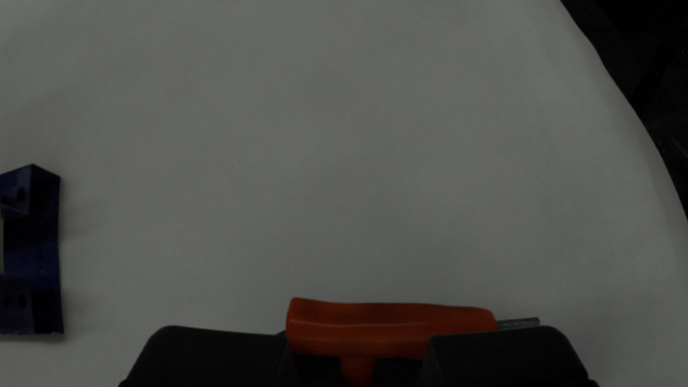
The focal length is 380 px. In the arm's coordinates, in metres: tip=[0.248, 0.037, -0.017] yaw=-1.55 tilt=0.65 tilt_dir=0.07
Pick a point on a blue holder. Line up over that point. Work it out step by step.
Blue holder: pixel (6, 238)
Spot straight below the gripper: (359, 358)
Error right in the image ≈ -0.300 m
Error up in the image ≈ 0.054 m
Image right, in the arm's axes = (cos(yaw), sin(yaw)) = (cos(-1.55), sin(-1.55)) = (0.021, -1.000)
Image up, in the arm's axes = (-sin(yaw), cos(yaw)) = (1.000, 0.021)
Move = error right × image right + error up × image up = -0.300 × (0.021, -1.000) + 0.054 × (1.000, 0.021) = (0.048, 0.301) m
Goal = tip + move = (0.248, 0.037) + (0.048, 0.301) = (0.296, 0.338) m
Distance to move = √(0.048² + 0.301²) = 0.305 m
Lined up before moving (within 0.02 m)? 0.305 ≥ 0.02, so no
